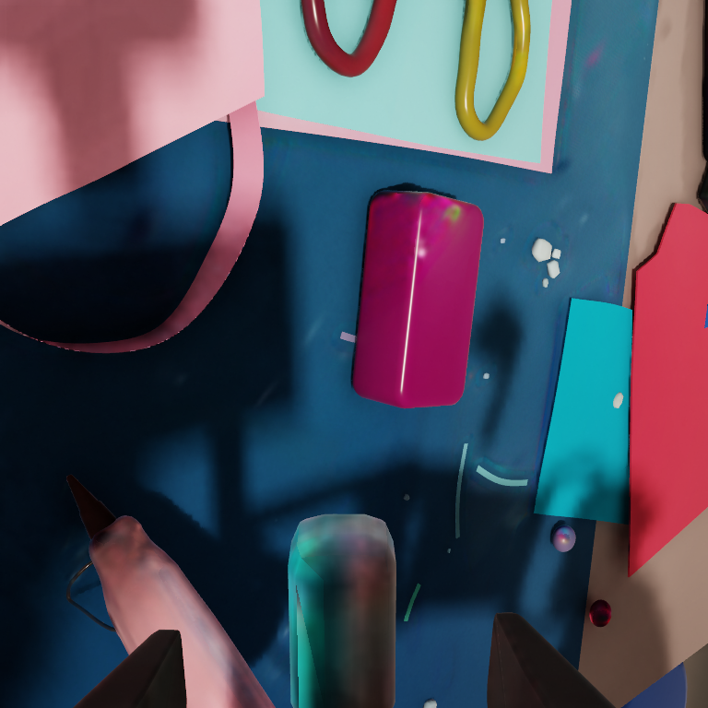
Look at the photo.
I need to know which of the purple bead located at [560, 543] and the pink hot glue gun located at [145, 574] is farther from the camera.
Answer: The purple bead.
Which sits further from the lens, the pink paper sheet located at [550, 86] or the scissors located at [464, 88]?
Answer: The pink paper sheet.
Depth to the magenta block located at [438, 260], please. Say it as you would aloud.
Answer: Thirty-four centimetres.
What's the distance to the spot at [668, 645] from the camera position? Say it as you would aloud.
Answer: Sixty-eight centimetres.
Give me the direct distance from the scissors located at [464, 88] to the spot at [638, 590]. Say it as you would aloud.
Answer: Forty-one centimetres.
